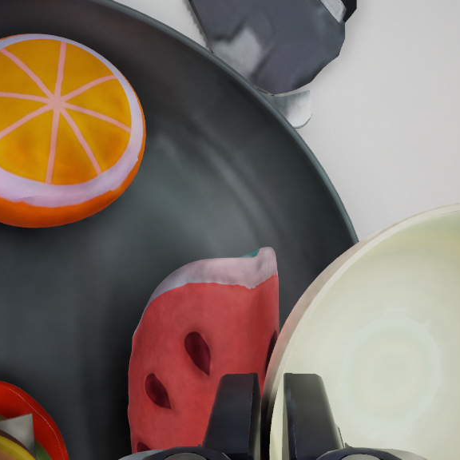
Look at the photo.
1. What is the Euclidean distance from the gripper fingertips to the orange plush fruit? (Unit: mm) Digits only.
105
